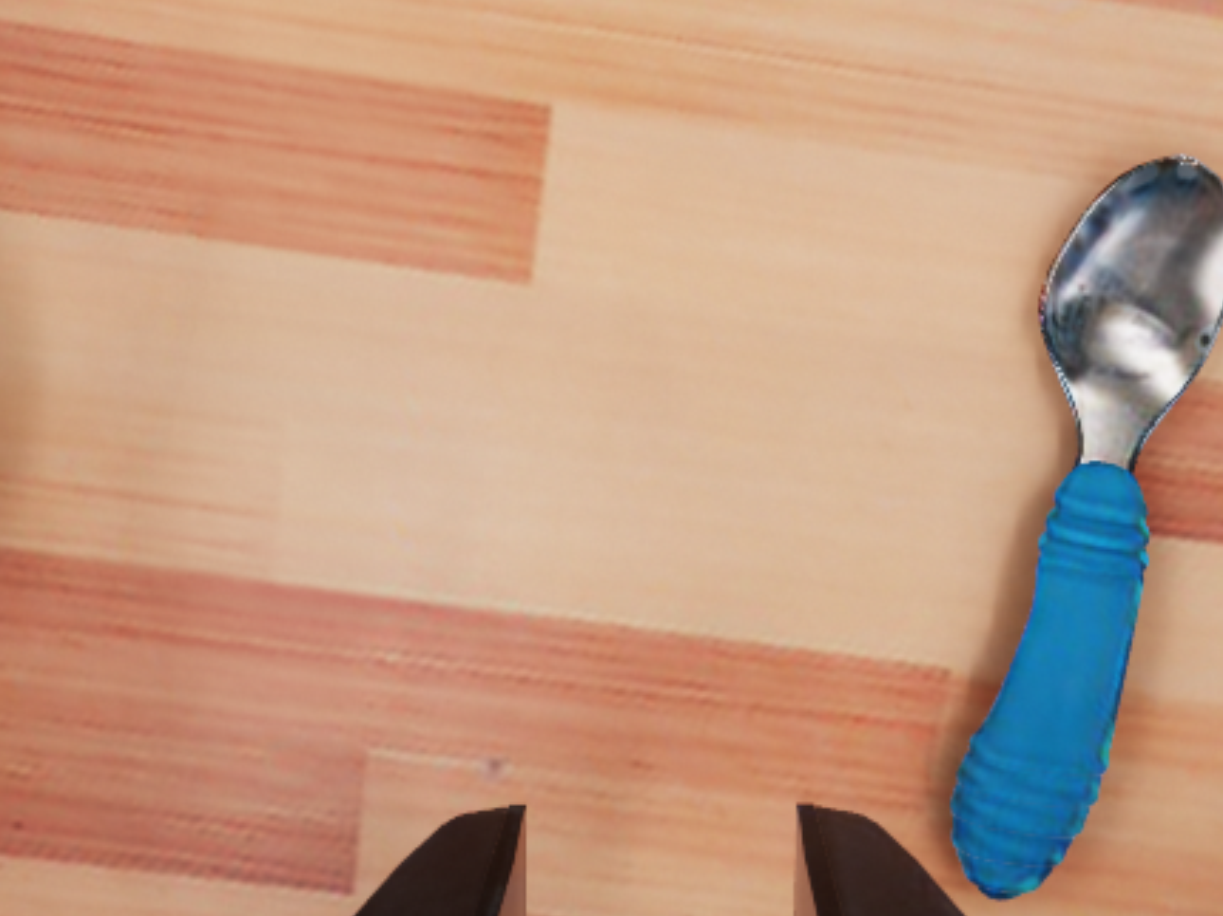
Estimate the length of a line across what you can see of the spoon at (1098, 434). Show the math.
Physical size ~ 13.7 cm
Opposite edges: (979, 889), (1172, 156)
Size in the image = sqrt((1172 - 979)**2 + (889 - 156)**2) = 758 px
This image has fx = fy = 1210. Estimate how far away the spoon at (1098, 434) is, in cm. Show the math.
Distance = focal length * physical size / size in the image = 1210 * 13.7 / 758 = 21.9 cm
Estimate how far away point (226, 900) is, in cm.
23.2
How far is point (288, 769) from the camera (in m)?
0.23
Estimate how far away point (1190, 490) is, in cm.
22.2
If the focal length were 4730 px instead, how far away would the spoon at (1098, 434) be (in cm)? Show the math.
Distance = focal length * physical size / size in the image = 4730 * 13.7 / 758 = 85.5 cm
